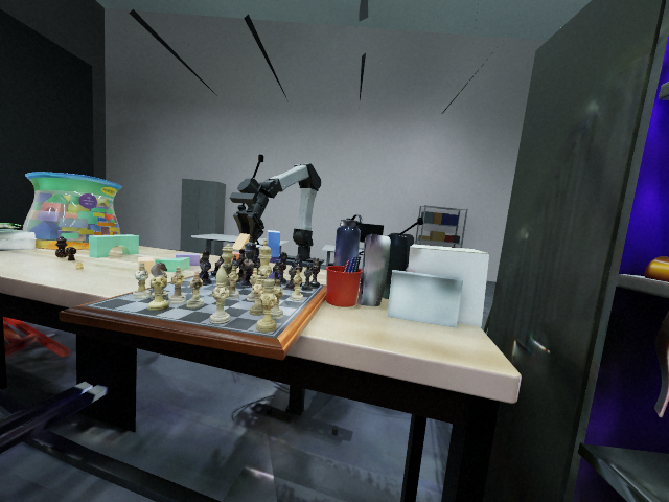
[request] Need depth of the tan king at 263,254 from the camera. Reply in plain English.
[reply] Looks like 55.4 cm.
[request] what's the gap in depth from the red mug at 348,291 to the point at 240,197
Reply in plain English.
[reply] The point at 240,197 is farther by 29.2 cm.
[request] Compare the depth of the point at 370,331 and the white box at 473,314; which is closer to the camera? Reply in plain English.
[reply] It looks like the point at 370,331 is nearer.
